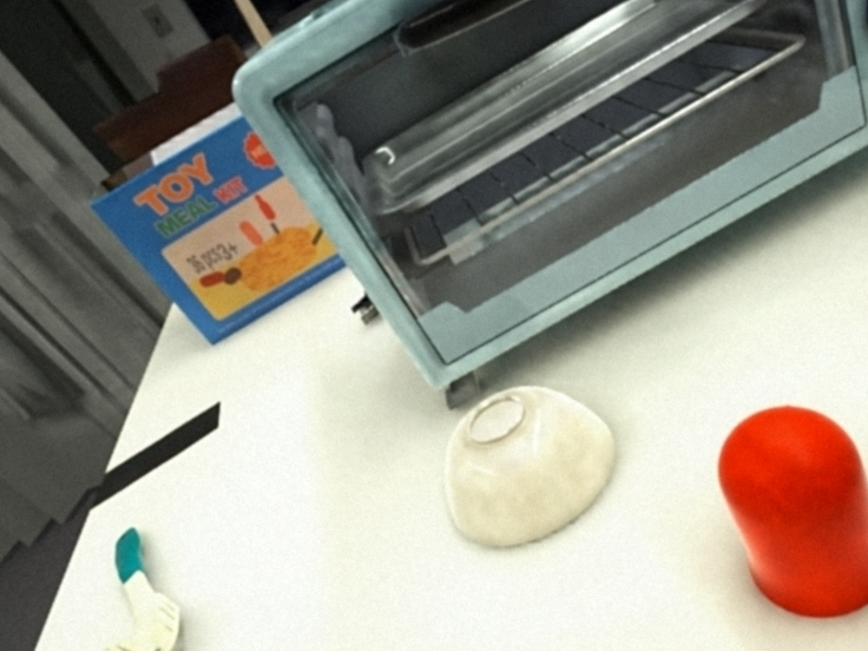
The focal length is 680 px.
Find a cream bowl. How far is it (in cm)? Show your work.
Location: (506, 499)
Edges: (459, 528), (581, 405)
Apparent size = √((581 − 459)² + (528 − 405)²) = 173 px
True size ≈ 7.7 cm
Distance = focal length × true size ÷ apparent size = 680 × 7.7 ÷ 173 = 30.3 cm
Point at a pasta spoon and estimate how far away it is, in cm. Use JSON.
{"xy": [152, 607], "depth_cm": 36.5}
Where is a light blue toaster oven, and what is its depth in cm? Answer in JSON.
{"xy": [469, 217], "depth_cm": 32.1}
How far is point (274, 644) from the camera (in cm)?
31.1
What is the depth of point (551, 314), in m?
0.356
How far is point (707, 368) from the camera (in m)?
0.320
